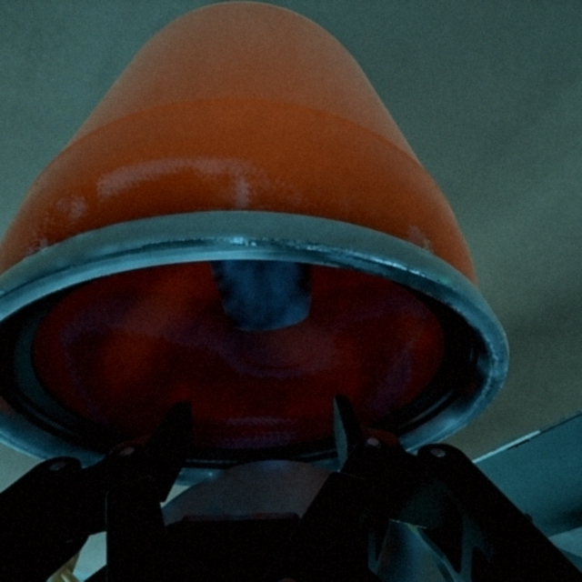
Input: Estimate the distance that separates the spot at (35, 150) and the spot at (105, 133).
A: 0.399 meters B: 0.254 meters
Output: B: 0.254 meters
Input: Is the spot at (105, 133) more distant from the camera than 0.06 meters?
A: Yes B: No
Output: A: Yes
Input: Along the optical axis, what's the offset from the spot at (33, 5) to the spot at (35, 150)?
A: 0.031 meters B: 0.053 meters C: 0.093 meters
Output: B: 0.053 meters
Input: Could you estimate how far the spot at (231, 540) is from the camera?
A: 0.057 meters B: 0.112 meters C: 0.080 meters
Output: C: 0.080 meters
Input: Please compare the spot at (345, 271) and the spot at (63, 496) and say which is nearer to the camera.
A: the spot at (63, 496) B: the spot at (345, 271)
Output: A: the spot at (63, 496)
Input: Along the viewing direction, how far away is the spot at (506, 352)?
A: 0.390 meters B: 0.190 meters C: 0.093 meters D: 0.801 meters
Output: C: 0.093 meters
Input: The spot at (506, 352) to the spot at (63, 496), how far?
A: 0.132 meters B: 0.263 meters
Output: A: 0.132 meters
